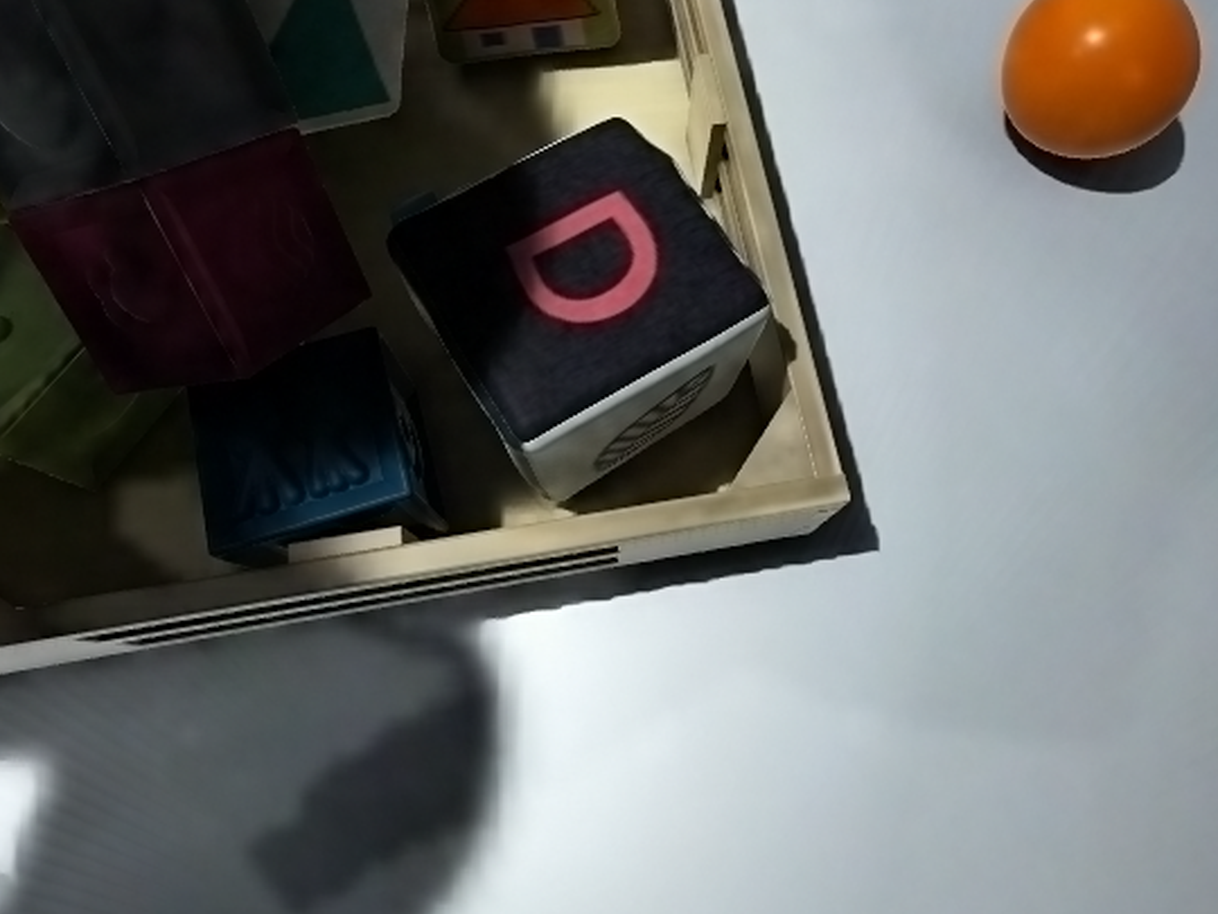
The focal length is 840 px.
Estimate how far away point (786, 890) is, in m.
0.25
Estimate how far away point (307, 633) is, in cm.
26.7
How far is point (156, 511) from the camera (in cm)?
27.2
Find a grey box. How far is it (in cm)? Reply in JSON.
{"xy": [48, 122], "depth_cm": 19.6}
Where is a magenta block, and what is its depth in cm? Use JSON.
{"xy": [165, 289], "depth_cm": 21.2}
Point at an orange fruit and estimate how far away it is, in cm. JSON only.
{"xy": [1086, 28], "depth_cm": 30.2}
